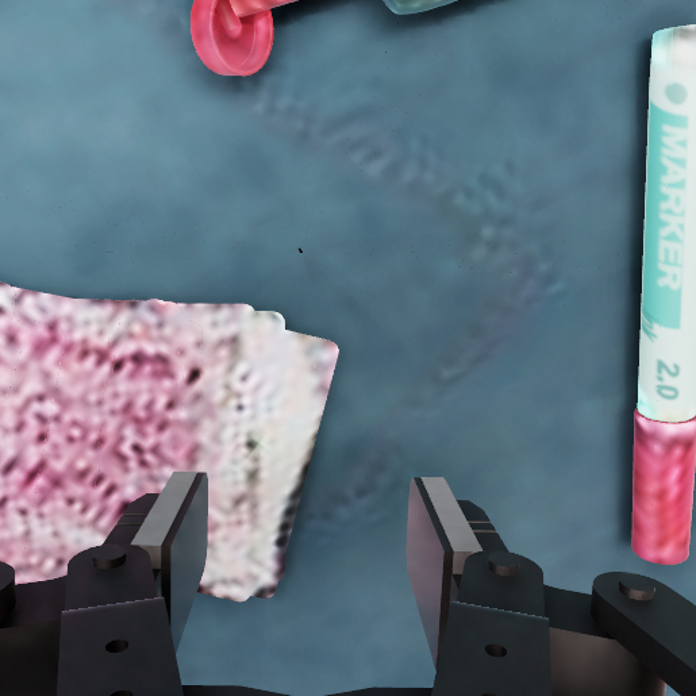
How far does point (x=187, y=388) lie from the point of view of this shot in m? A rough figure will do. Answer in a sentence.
That's 0.20 m.
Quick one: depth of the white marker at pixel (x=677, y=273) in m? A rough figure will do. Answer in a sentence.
It's roughly 0.19 m from the lens.
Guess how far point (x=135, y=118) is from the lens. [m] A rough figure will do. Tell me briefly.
Close to 0.18 m.
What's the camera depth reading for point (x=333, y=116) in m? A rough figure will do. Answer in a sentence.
Point (x=333, y=116) sits about 0.19 m away.
